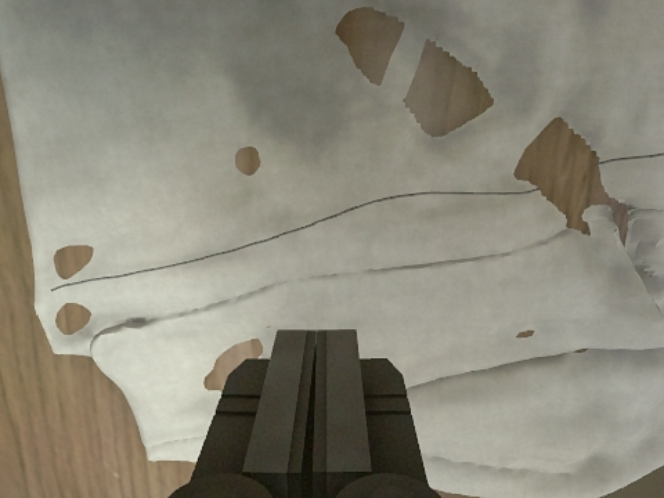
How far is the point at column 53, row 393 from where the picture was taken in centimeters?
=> ~18.0 cm
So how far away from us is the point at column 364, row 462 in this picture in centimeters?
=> ~6.4 cm
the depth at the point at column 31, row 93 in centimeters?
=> ~14.4 cm
